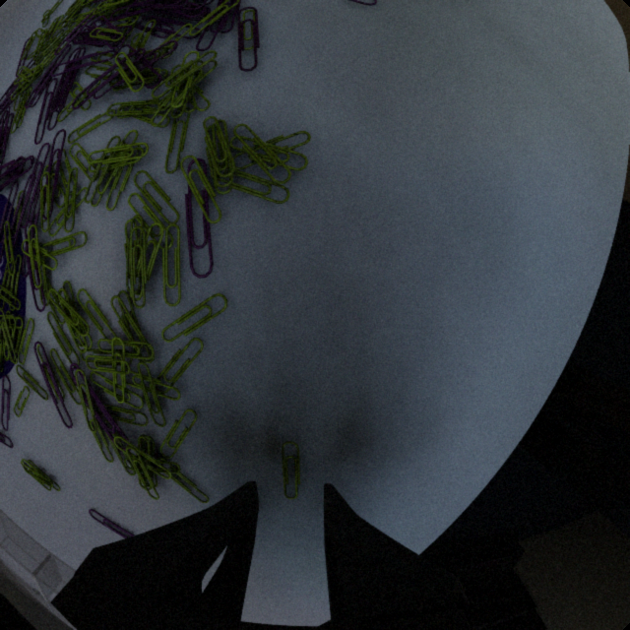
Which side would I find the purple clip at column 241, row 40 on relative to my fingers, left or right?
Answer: Left
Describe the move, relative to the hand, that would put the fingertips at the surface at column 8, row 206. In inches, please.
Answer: Left 7 inches, up 5 inches and forward 1 inch
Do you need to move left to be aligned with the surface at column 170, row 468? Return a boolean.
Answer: True
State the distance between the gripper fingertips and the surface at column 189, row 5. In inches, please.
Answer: 9 inches
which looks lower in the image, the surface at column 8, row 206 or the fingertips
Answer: The fingertips
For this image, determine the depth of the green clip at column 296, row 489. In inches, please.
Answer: 5 inches
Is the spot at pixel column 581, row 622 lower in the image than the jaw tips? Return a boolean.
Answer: True
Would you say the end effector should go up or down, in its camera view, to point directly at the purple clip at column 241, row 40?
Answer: Up
